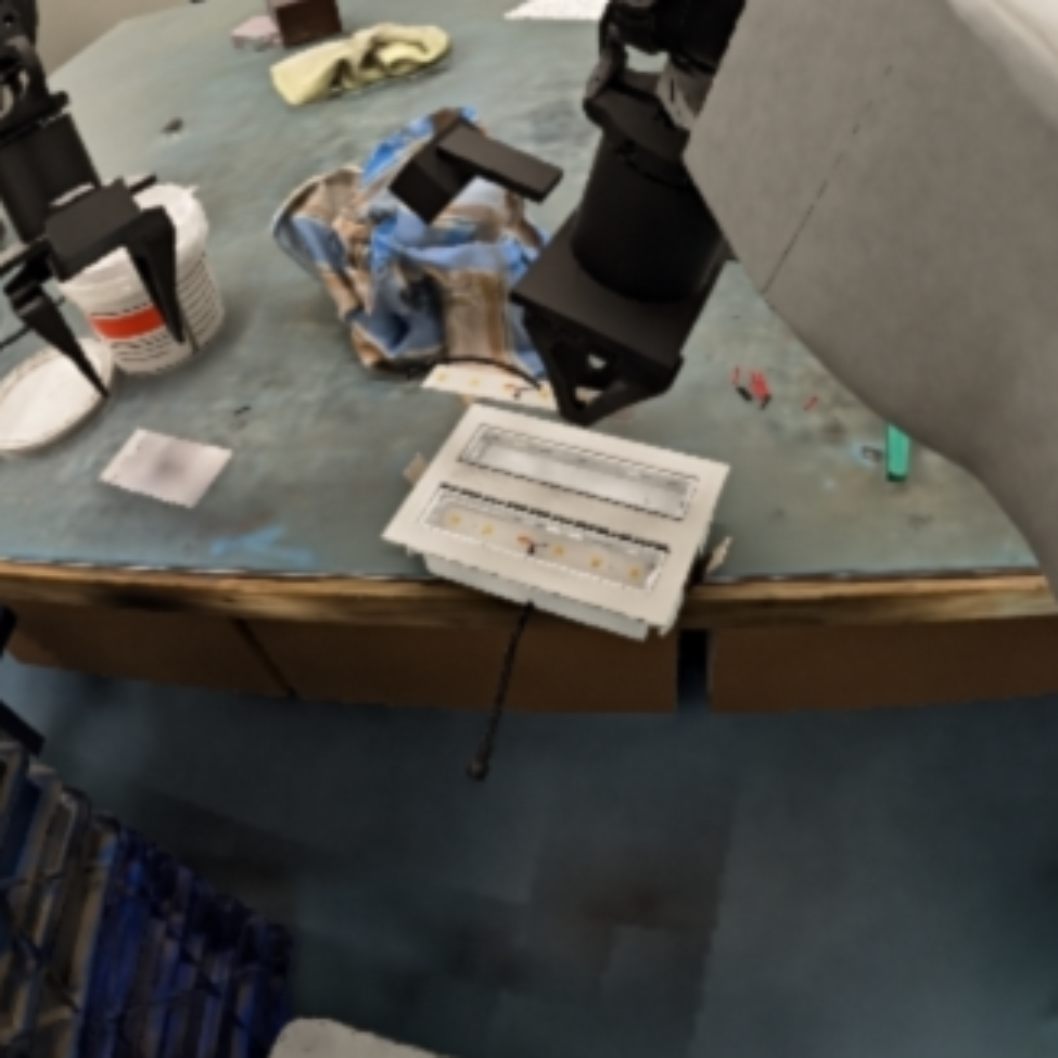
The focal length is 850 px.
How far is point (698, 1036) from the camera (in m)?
0.888
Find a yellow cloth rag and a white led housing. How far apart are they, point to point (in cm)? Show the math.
Yellow cloth rag: at (297, 79), depth ~ 94.0 cm
White led housing: at (564, 512), depth ~ 42.7 cm
Gap across the image ~ 59.0 cm
Depth gap = 94.0 - 42.7 = 51.3 cm
Distance = sqrt(gap across the image**2 + depth gap**2) = sqrt(59.0**2 + 51.3**2) = 78.2 cm
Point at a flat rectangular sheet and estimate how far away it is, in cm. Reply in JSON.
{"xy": [183, 486], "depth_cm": 51.2}
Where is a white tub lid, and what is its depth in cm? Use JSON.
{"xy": [56, 395], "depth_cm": 58.5}
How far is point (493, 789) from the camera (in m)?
1.159
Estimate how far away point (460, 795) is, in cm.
115.4
